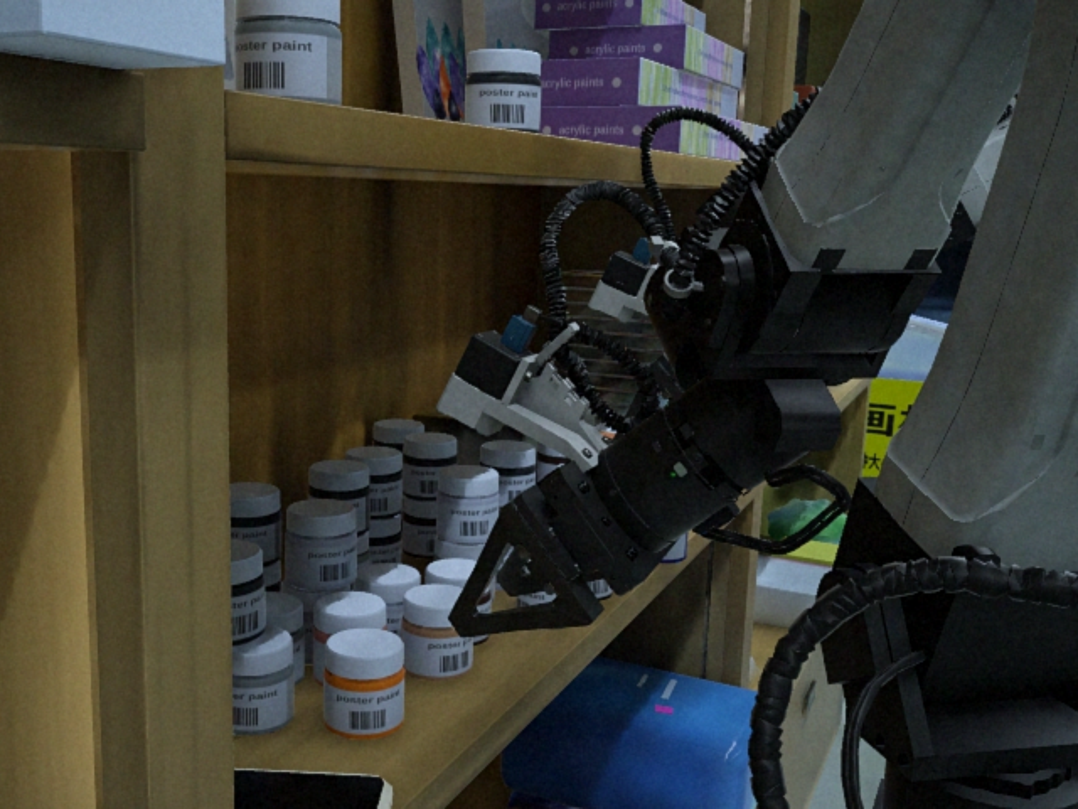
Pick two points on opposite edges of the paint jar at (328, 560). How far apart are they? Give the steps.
Physical size ~ 4.8 cm
Edge pixels: (285, 560), (356, 560)
Size in pixels = 356 - 285 = 71 px
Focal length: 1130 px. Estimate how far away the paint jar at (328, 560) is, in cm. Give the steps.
Depth = focal length * physical size / size in pixels = 1130 * 4.8 / 71 = 76.4 cm
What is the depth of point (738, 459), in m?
0.519
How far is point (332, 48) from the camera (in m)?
0.499
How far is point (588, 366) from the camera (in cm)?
126.4
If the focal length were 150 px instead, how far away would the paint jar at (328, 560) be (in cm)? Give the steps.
Depth = focal length * physical size / size in pixels = 150 * 4.8 / 71 = 10.1 cm
